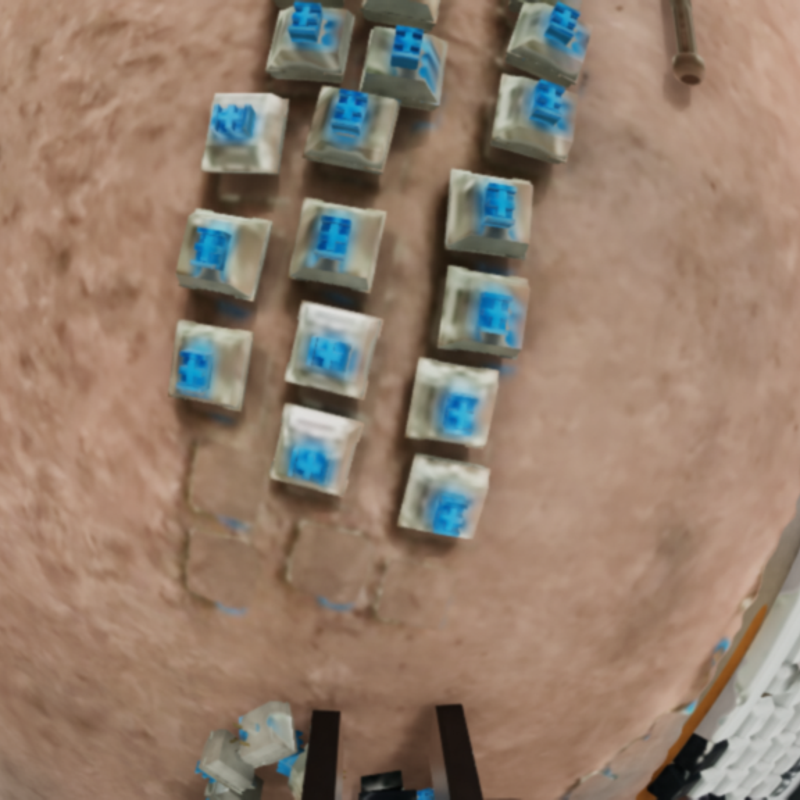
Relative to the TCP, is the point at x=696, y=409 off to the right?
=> Yes.
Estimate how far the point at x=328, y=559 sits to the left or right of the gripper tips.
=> Roughly 13 millimetres to the left for the point at x=328, y=559.
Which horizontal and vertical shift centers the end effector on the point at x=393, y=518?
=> Just 0 millimetres to the right and 59 millimetres up.
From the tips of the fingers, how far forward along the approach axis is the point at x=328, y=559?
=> 8 millimetres more.
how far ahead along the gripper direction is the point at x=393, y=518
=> 8 millimetres.
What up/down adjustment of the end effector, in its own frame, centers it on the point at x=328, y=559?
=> The TCP, moving up or down in the gripper frame to center on the point at x=328, y=559, needs to go 49 millimetres up.
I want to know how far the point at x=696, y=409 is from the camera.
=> 92 millimetres or so.
